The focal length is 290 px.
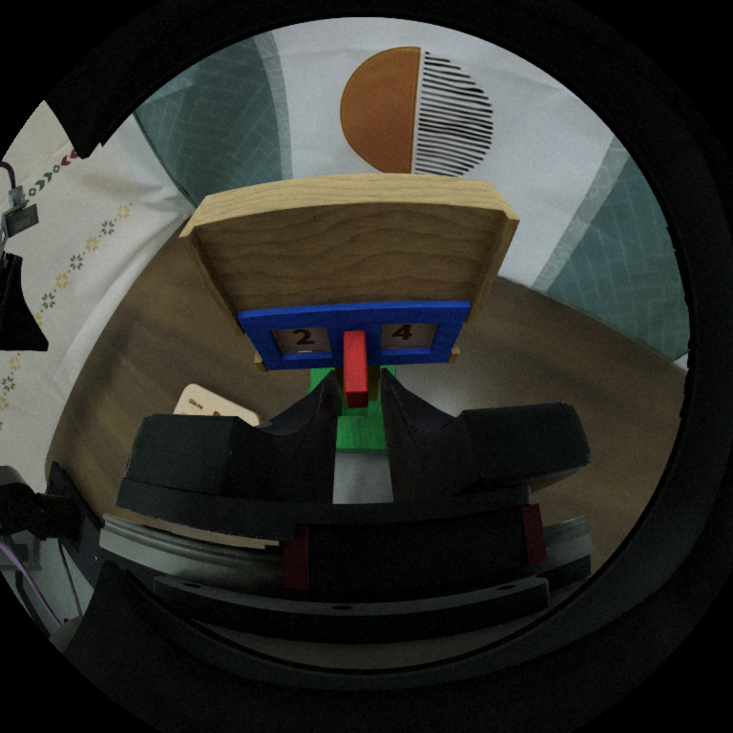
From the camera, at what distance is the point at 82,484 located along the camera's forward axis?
0.842 feet

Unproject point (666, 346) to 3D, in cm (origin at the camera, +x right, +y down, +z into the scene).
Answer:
(41.6, -2.7, 24.4)

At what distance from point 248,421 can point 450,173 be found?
31.8 centimetres

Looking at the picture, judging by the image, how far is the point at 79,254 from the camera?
0.282 m

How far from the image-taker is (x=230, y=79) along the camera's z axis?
181 millimetres

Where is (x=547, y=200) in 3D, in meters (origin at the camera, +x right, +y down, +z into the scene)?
(0.176, -0.161, 0.210)

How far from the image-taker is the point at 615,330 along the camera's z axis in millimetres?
279

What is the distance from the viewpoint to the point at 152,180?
1.024 feet

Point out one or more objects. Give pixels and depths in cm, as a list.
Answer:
- wooden box (312, 247): 7.4 cm

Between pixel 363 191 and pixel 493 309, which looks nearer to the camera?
pixel 363 191

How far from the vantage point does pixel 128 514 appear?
241 millimetres

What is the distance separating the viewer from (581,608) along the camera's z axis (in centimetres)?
0.8

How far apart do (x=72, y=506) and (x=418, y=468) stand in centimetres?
47.1

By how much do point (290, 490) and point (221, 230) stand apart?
68mm

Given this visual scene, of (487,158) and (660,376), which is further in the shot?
(660,376)

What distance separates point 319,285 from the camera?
3.45 inches

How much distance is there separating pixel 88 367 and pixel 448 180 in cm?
57.1
